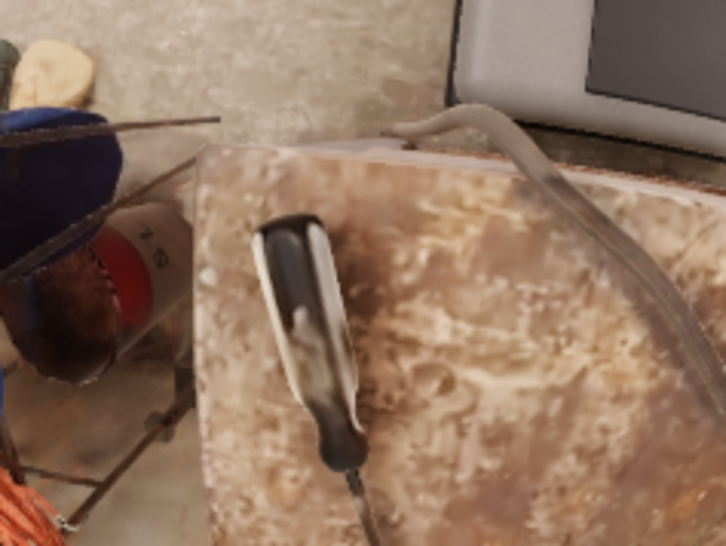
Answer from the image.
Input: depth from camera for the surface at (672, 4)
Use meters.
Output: 0.504 metres.
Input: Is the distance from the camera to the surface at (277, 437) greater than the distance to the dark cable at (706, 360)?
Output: Yes.
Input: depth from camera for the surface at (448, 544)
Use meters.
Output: 0.162 metres.
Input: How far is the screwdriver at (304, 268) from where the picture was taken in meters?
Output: 0.126 metres.
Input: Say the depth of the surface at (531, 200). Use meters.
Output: 0.135 metres.
